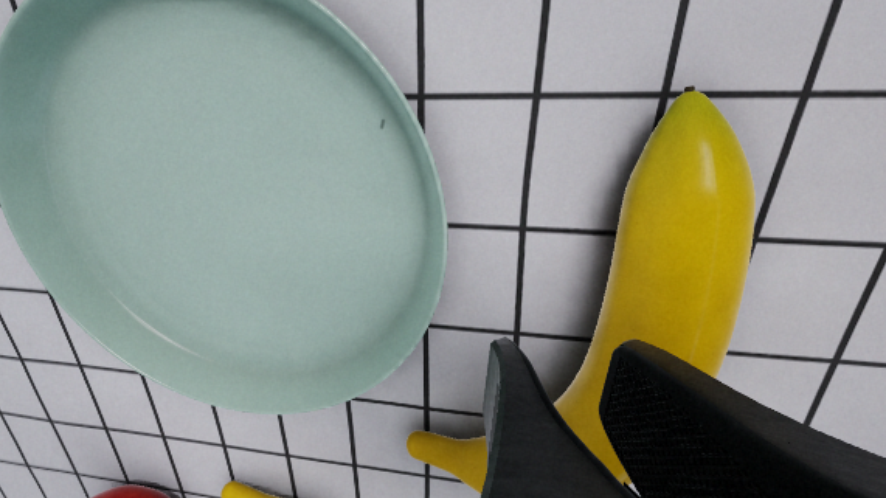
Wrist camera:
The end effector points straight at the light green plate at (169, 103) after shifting 12.1 cm left and 6.1 cm up.
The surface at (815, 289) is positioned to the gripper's right.
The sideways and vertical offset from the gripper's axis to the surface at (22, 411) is 26.9 cm left and 12.8 cm down.
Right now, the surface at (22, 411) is 33.5 cm from the gripper tips.
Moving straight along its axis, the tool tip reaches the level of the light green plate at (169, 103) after 9.3 cm.
